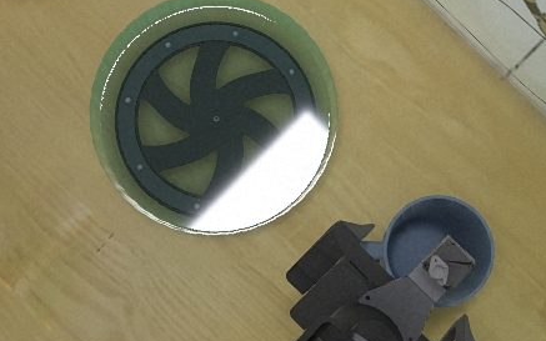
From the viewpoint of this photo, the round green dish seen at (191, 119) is 97.4 cm away.
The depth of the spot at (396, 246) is 97.4 cm.
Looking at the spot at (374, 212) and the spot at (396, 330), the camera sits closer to the spot at (396, 330).
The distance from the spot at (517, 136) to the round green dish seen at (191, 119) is 28.9 cm.
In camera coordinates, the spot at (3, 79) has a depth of 99.1 cm.
